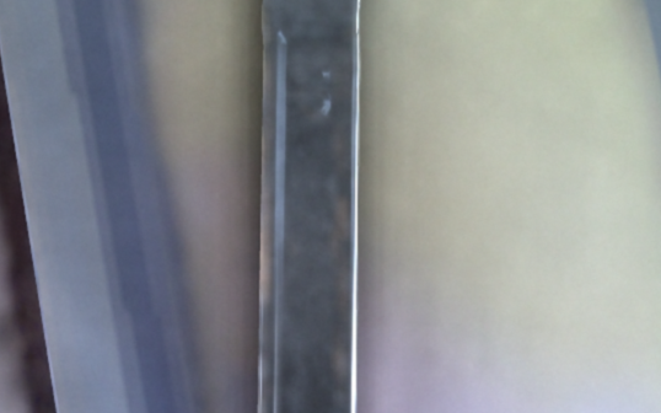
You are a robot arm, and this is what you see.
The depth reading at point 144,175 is 101 mm.
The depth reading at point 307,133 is 95 mm.
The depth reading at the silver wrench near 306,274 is 94 mm.
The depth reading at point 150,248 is 100 mm.
